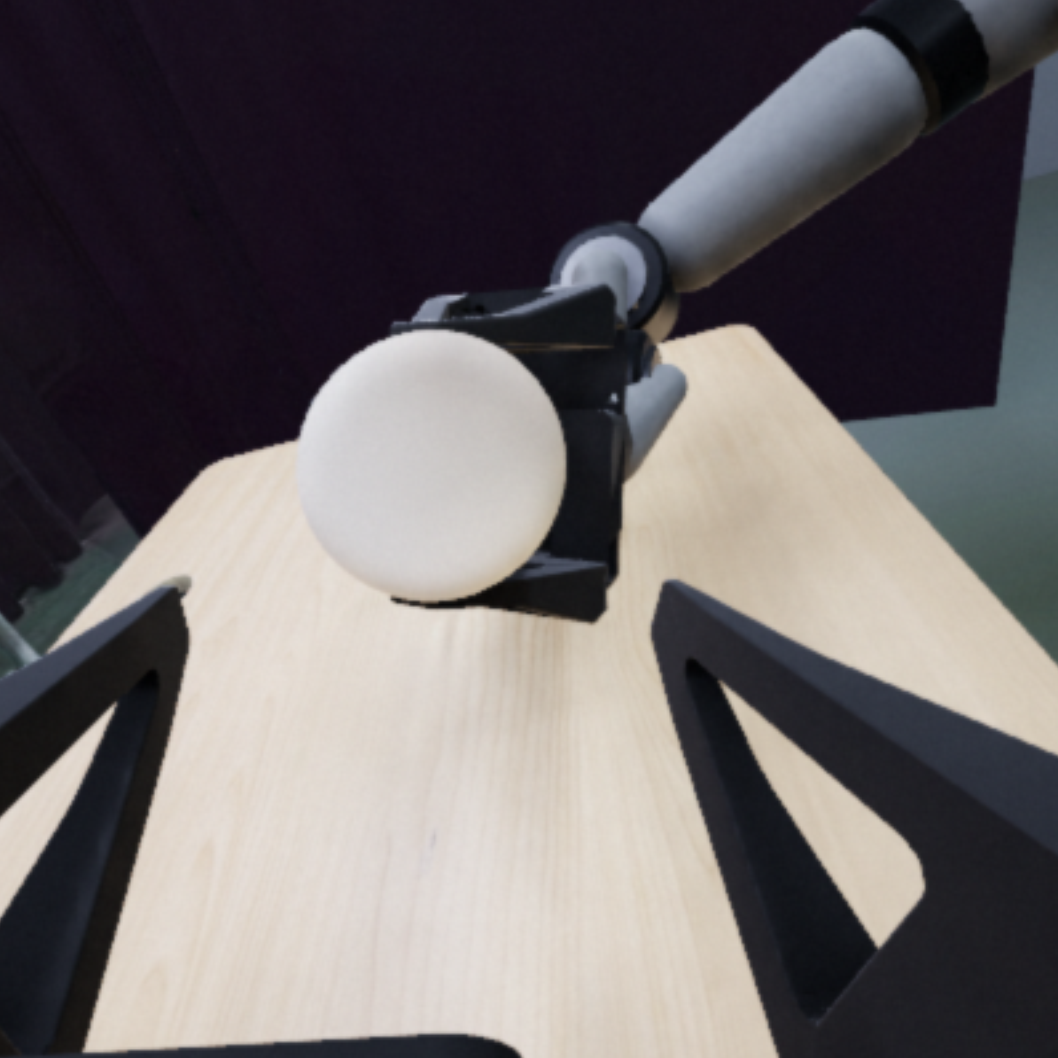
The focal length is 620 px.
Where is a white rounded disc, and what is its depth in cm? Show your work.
Pixel: (482, 463)
Edges: (335, 562), (527, 369)
Apparent size = √((527 − 335)² + (562 − 369)²) = 272 px
Real size ≈ 6.3 cm
Depth = focal length × real size ÷ apparent size = 620 × 6.3 ÷ 272 = 14.4 cm
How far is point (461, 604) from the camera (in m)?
0.163
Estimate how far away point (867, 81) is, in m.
0.270
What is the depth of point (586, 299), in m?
0.187
